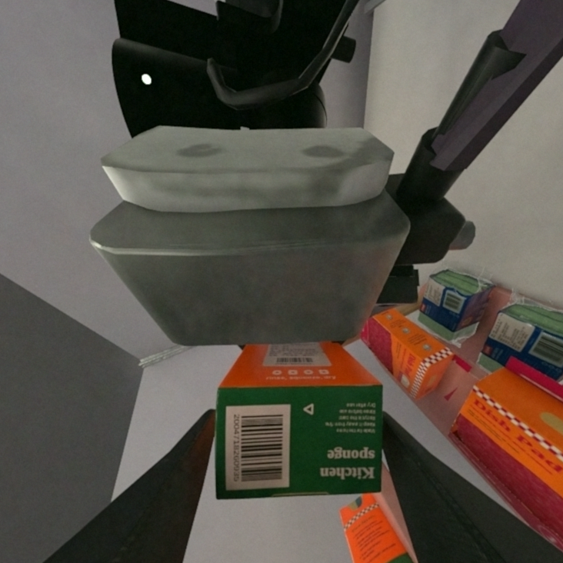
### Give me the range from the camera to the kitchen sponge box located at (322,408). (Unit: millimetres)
72 mm

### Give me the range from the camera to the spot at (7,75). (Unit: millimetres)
296 mm

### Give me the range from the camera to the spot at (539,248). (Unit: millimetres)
246 mm

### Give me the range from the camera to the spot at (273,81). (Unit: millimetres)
110 mm

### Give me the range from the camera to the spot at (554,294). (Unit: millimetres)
245 mm

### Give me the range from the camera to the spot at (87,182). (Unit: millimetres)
388 mm

